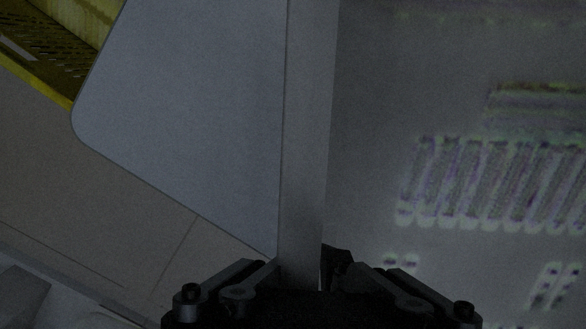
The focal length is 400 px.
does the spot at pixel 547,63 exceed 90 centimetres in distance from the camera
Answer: no
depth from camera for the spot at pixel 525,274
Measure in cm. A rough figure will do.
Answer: 46 centimetres
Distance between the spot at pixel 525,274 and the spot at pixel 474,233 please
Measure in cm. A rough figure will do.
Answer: 8 centimetres
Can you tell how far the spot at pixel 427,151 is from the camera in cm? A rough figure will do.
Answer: 42 centimetres
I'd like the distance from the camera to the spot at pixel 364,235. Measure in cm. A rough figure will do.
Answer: 45 centimetres
